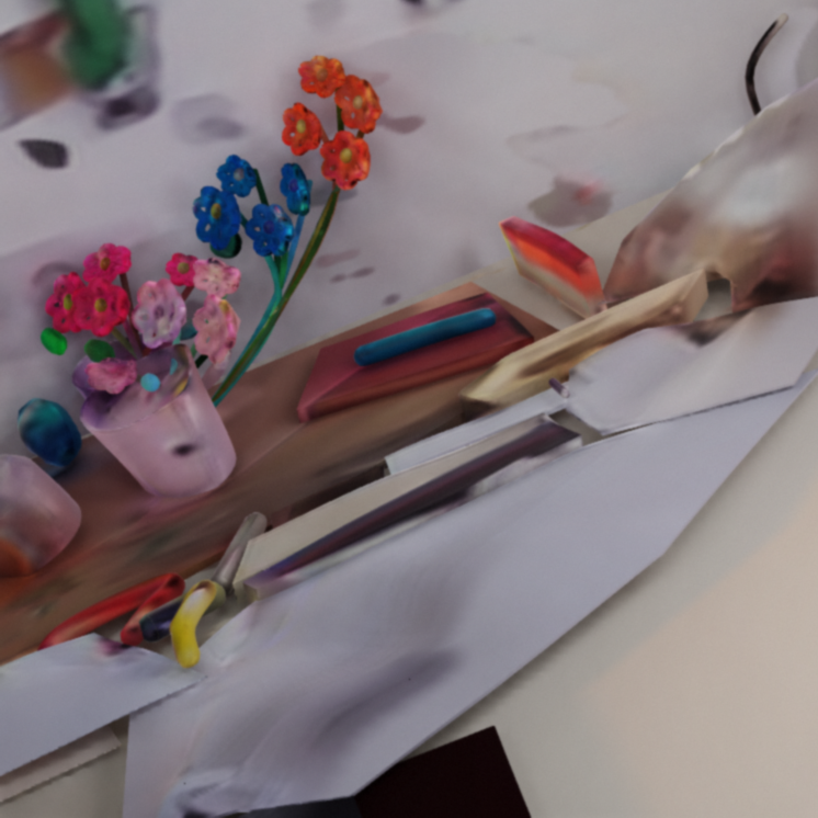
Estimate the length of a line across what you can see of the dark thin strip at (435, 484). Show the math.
Physical size ≈ 22.0 cm
Edge pixels: (233, 581), (559, 425)
Apparent size = √((559 - 233)² + (581 - 425)²) = 361 px
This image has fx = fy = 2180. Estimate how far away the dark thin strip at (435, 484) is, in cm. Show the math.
Distance from the camera = focal length · physical size / apparent size = 2180 · 22.0 / 361 = 132.9 cm
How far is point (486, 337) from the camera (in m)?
1.45
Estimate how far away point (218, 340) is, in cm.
133.9
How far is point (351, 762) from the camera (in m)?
1.03
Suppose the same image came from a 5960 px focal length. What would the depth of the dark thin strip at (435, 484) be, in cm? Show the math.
Distance from the camera = focal length · physical size / apparent size = 5960 · 22.0 / 361 = 363.2 cm
